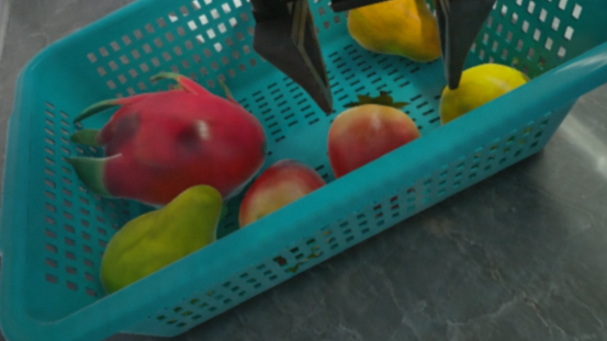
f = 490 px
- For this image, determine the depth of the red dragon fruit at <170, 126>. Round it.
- The red dragon fruit at <170, 126> sits about 0.31 m away.
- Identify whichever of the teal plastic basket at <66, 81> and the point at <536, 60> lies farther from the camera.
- The teal plastic basket at <66, 81> is further away.
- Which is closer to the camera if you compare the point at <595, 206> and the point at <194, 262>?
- Looks like the point at <194, 262>.
